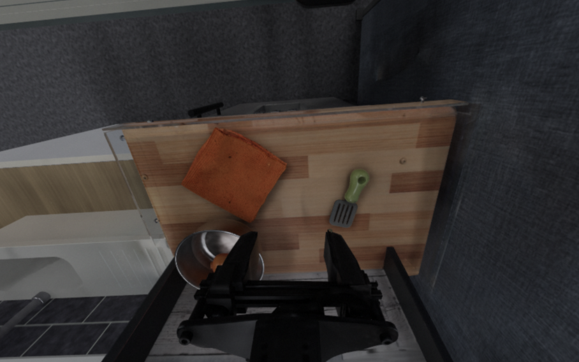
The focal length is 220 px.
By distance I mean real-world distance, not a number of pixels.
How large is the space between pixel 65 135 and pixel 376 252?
1204 millimetres

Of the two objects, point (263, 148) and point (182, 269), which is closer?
point (263, 148)

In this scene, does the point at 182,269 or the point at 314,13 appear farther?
the point at 314,13

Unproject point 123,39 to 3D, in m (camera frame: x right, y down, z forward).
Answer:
(-0.548, -0.470, 0.756)

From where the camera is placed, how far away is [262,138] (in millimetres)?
269

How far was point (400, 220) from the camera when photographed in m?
0.311

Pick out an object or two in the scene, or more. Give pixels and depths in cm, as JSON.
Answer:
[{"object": "orange cloth", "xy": [231, 180], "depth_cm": 28.3}]

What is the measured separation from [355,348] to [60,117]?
1229 millimetres

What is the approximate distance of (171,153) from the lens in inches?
11.03

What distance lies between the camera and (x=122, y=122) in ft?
2.844

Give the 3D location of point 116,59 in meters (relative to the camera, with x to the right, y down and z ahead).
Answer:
(-0.592, -0.416, 0.781)

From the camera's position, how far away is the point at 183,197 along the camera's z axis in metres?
0.306

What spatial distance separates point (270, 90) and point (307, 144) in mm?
610

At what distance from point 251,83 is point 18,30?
767 mm

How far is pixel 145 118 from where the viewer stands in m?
0.859

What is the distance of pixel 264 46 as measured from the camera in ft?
2.461

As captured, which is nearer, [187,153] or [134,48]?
[187,153]

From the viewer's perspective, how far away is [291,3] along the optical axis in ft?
2.303
